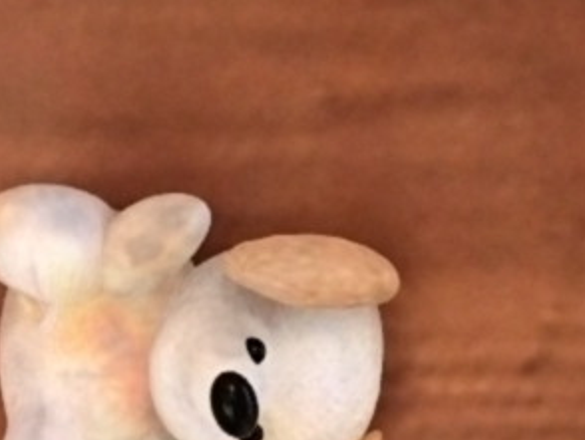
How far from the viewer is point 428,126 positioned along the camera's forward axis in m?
0.237

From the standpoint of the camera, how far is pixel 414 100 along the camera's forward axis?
0.775ft

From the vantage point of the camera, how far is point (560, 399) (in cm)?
23.9

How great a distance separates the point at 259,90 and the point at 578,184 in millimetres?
52

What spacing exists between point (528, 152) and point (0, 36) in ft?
0.284

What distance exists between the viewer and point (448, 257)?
9.35 inches

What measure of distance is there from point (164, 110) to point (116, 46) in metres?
0.013

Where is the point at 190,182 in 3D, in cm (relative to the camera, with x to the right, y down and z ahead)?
(-1.6, -0.6, 23.8)

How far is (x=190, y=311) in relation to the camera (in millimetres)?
211

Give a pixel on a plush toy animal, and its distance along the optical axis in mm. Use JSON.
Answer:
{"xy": [197, 369], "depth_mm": 206}

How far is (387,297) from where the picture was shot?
21.6 centimetres

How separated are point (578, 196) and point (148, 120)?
0.069 m

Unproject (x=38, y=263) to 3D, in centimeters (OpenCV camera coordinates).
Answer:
(-3.5, 0.6, 20.3)

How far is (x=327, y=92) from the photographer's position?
0.236 meters

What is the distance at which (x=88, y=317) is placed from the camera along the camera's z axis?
0.216 metres
